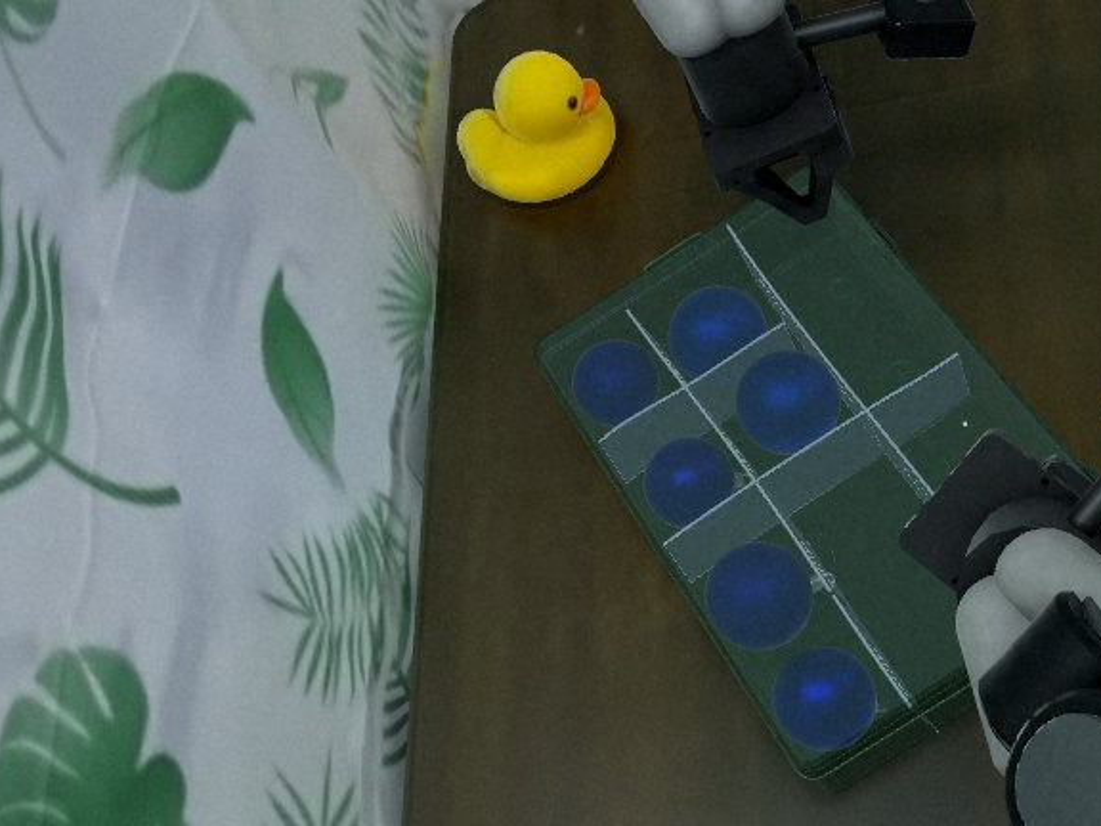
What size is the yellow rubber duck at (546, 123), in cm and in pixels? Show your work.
Physical size ≈ 9.1 cm
Endpoints: (492, 193), (582, 78)
Apparent size = sqrt((582 - 492)^2 + (193 - 78)^2) = 146 px
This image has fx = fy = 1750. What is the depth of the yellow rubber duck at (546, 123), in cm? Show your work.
Depth = focal length * physical size / apparent size = 1750 * 9.1 / 146 = 109.1 cm
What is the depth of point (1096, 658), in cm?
60.2
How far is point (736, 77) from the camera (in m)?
0.833
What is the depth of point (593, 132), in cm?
108.3
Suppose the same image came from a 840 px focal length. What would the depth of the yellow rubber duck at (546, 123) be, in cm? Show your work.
Depth = focal length * physical size / apparent size = 840 * 9.1 / 146 = 52.4 cm
